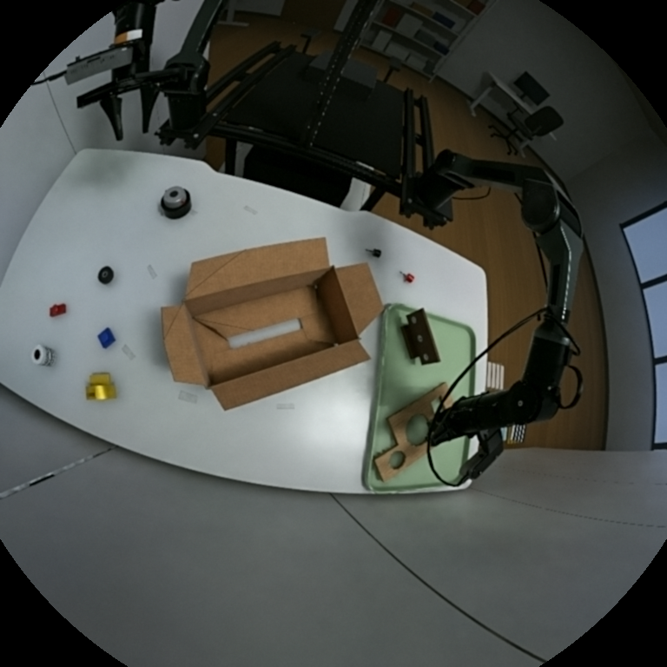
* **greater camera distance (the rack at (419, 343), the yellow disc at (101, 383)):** the rack
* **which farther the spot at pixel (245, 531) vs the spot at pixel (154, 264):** the spot at pixel (154, 264)
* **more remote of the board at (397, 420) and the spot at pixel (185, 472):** the board at (397, 420)
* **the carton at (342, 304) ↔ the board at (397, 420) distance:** 9.6 in
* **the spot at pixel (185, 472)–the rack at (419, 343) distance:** 19.4 in
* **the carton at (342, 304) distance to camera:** 16.7 in
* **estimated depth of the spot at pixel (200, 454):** 14.7 in
